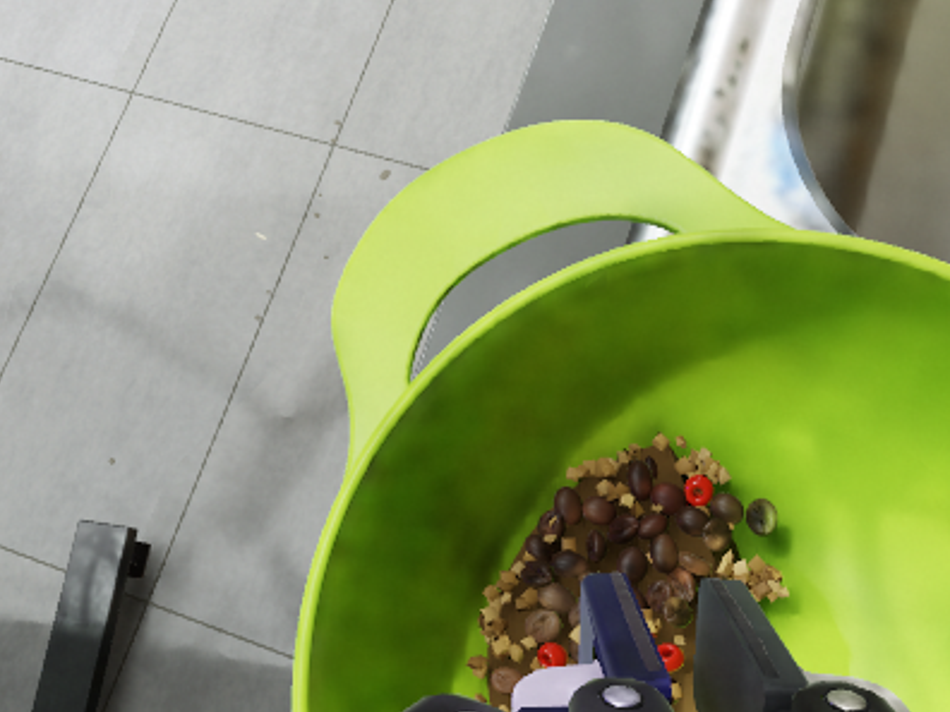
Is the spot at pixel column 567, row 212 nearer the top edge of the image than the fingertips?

yes

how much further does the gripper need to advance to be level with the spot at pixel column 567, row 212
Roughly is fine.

8 centimetres

